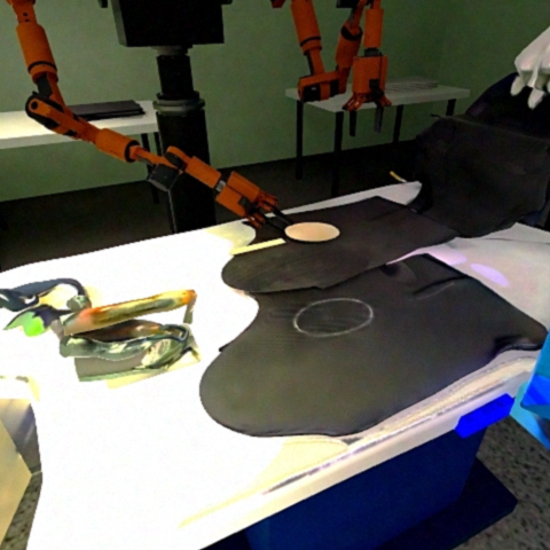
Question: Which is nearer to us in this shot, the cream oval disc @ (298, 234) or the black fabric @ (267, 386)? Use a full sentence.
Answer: Of the cream oval disc @ (298, 234) and the black fabric @ (267, 386), the camera is closer to the black fabric.

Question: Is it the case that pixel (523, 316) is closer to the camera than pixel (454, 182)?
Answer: Yes

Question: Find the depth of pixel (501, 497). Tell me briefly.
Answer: The camera is separated from pixel (501, 497) by 1192 mm.

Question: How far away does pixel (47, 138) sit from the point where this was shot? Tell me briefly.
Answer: The distance from the camera to pixel (47, 138) is 2166 mm.

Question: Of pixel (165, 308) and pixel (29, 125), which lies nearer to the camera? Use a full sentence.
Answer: Comparing pixel (165, 308) with pixel (29, 125), the nearer to the camera is pixel (165, 308).

